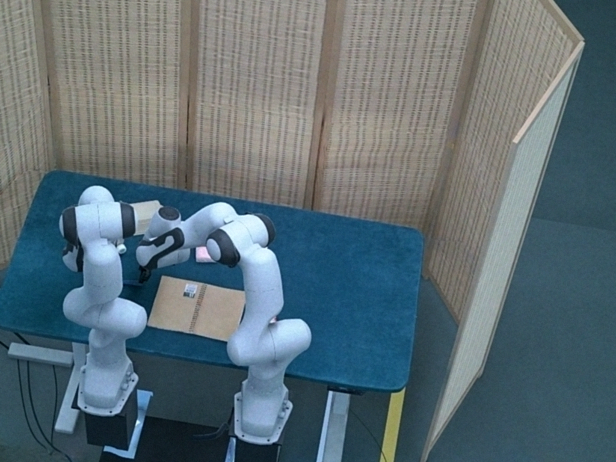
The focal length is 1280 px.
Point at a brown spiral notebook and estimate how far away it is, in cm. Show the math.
Pixel: (220, 320)
Endpoints: (154, 300), (241, 317)
Apparent span = √((241 - 154)² + (317 - 300)²) = 89 px
Physical span ≈ 29.6 cm
Depth = focal length × physical span / apparent span = 1280 × 29.6 / 89 = 425.7 cm
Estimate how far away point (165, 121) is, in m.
4.732
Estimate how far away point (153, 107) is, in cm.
468.0
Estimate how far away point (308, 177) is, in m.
4.864
